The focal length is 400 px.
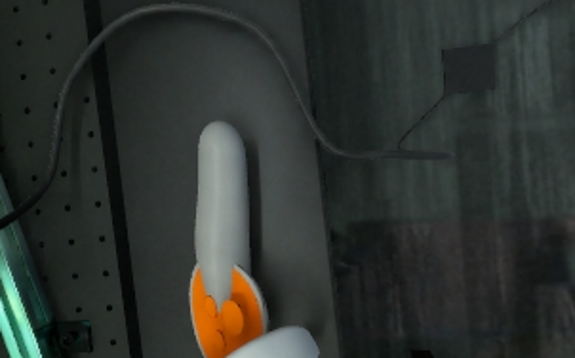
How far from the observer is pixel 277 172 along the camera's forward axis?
27.6 cm

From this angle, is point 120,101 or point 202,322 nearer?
point 202,322

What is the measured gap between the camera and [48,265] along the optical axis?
276 mm

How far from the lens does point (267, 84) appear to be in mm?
279

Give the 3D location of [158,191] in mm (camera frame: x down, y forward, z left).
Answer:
(10, 284, 97)

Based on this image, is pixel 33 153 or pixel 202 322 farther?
pixel 33 153

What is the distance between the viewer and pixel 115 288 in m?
0.271

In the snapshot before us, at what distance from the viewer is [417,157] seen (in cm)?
26.4

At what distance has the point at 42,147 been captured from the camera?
0.279 meters

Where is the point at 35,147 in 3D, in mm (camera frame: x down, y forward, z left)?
(-23, 280, 191)

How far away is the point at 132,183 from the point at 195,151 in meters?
0.055

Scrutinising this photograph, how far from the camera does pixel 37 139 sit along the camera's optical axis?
280 millimetres

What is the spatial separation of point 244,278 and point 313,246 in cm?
5.7

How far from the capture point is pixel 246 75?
0.281 meters

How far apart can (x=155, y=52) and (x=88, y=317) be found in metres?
0.201

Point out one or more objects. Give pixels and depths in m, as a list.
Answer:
- controller (242,355): 0.191 m

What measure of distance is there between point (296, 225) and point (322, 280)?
41 millimetres
